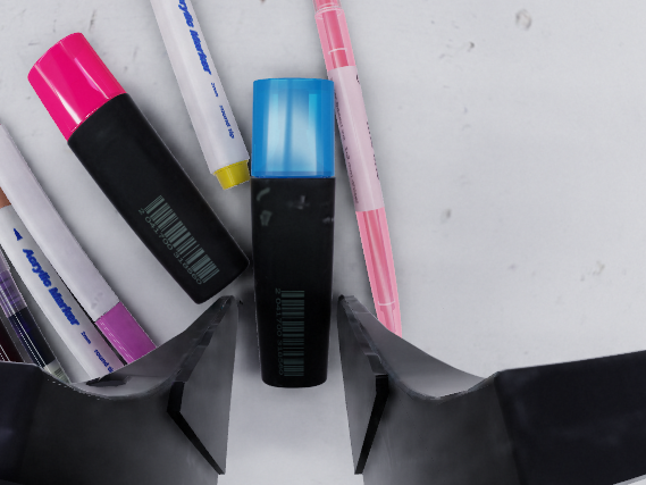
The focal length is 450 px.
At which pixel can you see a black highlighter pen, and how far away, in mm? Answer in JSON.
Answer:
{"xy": [294, 309], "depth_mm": 147}

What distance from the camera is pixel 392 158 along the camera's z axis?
0.15m

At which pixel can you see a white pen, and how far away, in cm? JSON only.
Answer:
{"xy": [59, 256], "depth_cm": 14.4}

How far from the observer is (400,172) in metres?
0.16

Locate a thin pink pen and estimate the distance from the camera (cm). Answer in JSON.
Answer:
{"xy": [354, 151], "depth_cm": 14.4}

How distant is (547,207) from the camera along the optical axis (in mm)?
161

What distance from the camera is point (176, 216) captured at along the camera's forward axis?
0.462 feet

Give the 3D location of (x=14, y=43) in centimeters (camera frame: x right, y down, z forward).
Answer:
(-12.4, -8.1, 14.0)

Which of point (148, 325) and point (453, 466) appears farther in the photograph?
point (148, 325)

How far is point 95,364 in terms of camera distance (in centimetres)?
15.1

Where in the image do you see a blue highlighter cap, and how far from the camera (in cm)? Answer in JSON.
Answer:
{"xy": [284, 134], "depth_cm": 13.5}

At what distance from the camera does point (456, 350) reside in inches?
6.65

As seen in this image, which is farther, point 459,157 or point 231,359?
point 459,157

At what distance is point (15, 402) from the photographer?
3.2 cm

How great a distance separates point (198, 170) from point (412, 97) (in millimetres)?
80

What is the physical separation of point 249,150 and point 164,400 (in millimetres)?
100

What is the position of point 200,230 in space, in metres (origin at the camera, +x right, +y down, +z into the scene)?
(-0.040, -0.004, 0.143)

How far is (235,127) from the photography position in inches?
5.74

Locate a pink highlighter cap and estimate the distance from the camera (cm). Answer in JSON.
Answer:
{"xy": [76, 78], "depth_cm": 12.9}

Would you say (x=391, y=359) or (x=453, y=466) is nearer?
(x=453, y=466)

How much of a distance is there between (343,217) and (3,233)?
0.13 meters

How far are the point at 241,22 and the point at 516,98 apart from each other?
104mm
